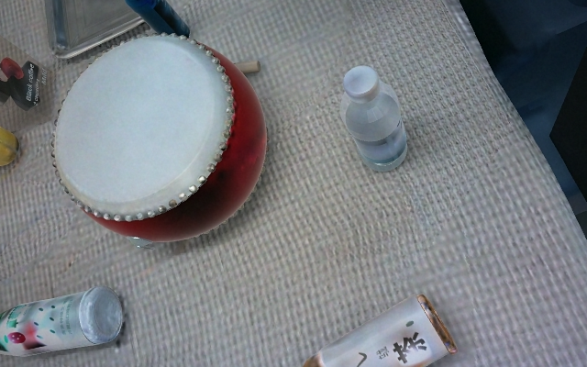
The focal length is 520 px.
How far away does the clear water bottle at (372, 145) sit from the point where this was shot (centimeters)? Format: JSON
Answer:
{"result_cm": 51.2}
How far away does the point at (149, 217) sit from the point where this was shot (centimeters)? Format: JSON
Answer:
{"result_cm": 52.6}
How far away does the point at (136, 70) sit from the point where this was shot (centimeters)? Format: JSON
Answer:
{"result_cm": 56.9}
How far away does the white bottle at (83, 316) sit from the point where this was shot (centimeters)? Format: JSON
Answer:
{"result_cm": 57.1}
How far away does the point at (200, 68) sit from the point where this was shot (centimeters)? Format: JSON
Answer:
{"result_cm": 54.6}
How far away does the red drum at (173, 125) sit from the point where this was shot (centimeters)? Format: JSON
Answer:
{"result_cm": 53.3}
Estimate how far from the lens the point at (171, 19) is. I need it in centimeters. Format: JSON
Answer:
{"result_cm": 68.2}
